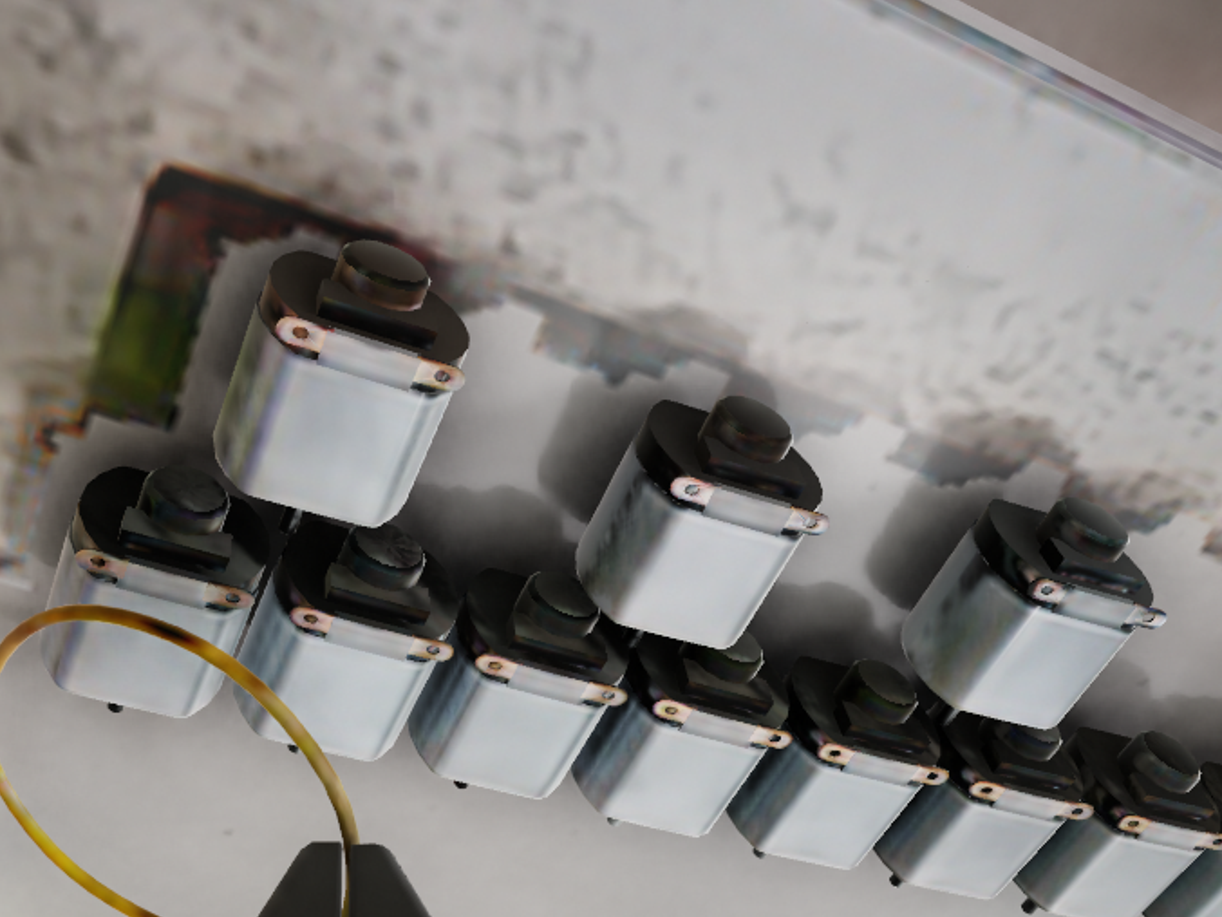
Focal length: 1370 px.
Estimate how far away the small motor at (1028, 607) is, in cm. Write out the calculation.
Actual size ~ 2.5 cm
Endpoints: (938, 694), (1119, 522)
Size in pixels = sqrt((1119 - 938)**2 + (694 - 522)**2) = 250 px
Depth = focal length * actual size / size in pixels = 1370 * 2.5 / 250 = 13.7 cm
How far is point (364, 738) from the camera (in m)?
0.142
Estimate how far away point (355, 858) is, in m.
0.109
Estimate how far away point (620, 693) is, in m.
0.140
